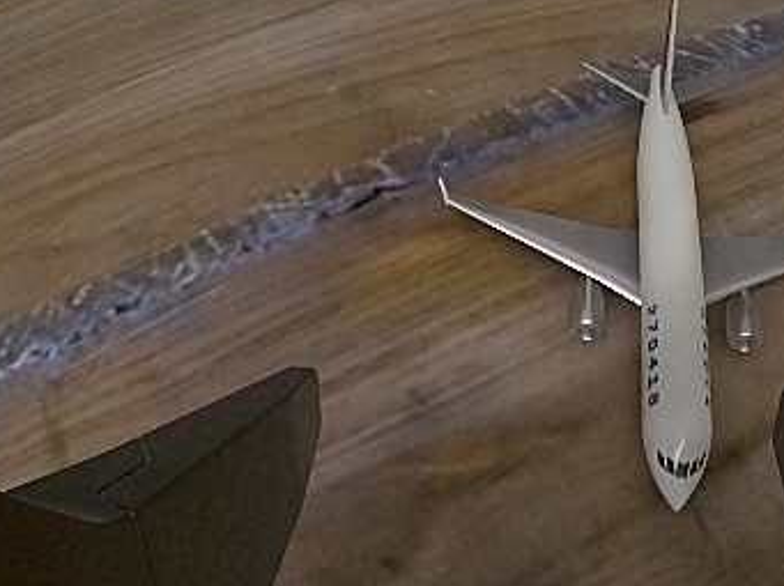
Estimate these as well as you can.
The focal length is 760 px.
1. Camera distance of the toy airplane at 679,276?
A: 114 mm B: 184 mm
B
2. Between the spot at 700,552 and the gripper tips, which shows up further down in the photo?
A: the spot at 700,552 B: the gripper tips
A
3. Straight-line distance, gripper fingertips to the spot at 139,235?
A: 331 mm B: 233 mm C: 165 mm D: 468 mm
C
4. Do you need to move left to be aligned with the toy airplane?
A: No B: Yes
A
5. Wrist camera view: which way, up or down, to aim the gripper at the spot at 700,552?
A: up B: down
B
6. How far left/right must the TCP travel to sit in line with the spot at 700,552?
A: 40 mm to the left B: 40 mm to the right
B
